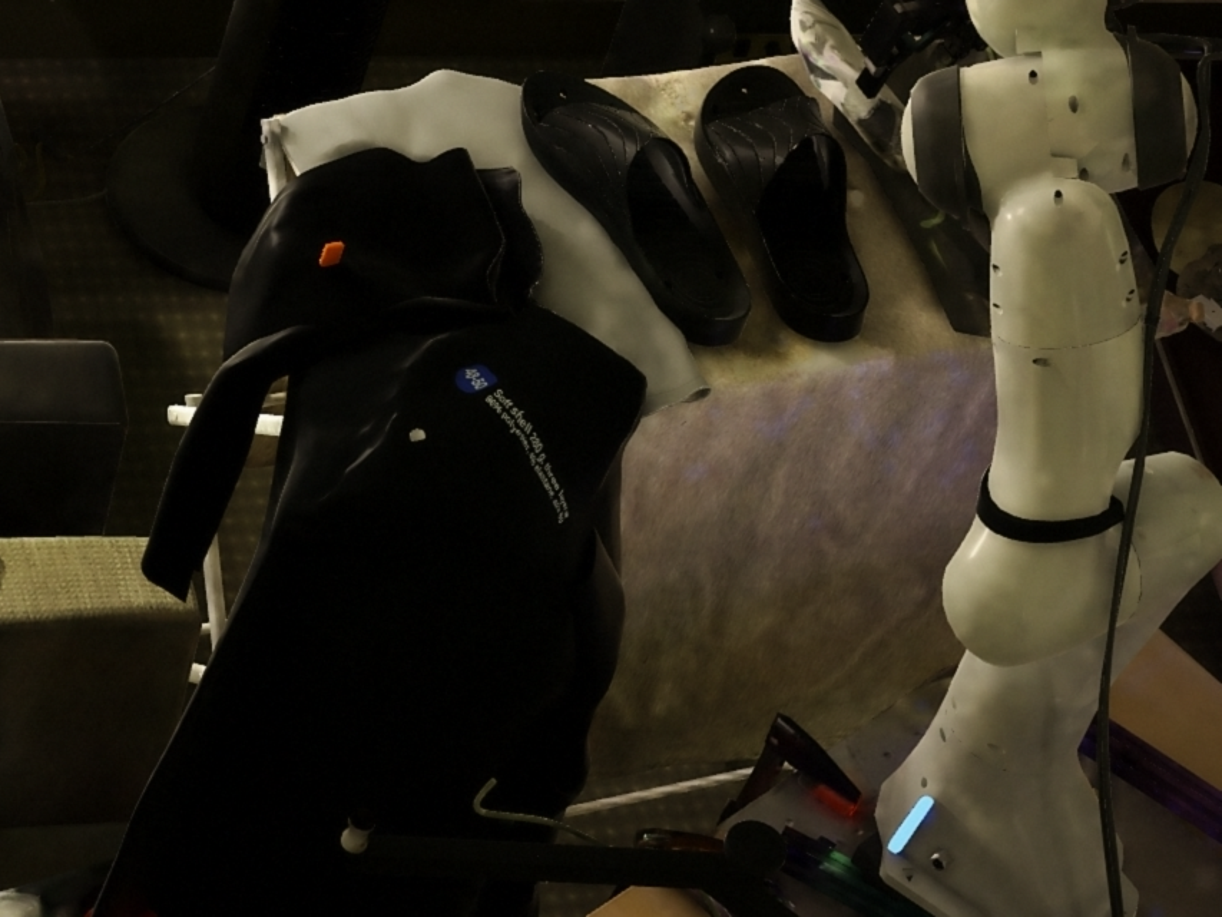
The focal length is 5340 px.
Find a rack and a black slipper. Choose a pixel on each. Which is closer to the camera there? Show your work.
Rack: at (672, 787), depth ≈ 521.6 cm
Black slipper: at (792, 242), depth ≈ 448.4 cm
Comparison: 448.4 < 521.6
Closer: black slipper
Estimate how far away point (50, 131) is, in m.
5.85
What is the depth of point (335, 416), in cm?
426.7
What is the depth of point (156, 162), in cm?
581.4
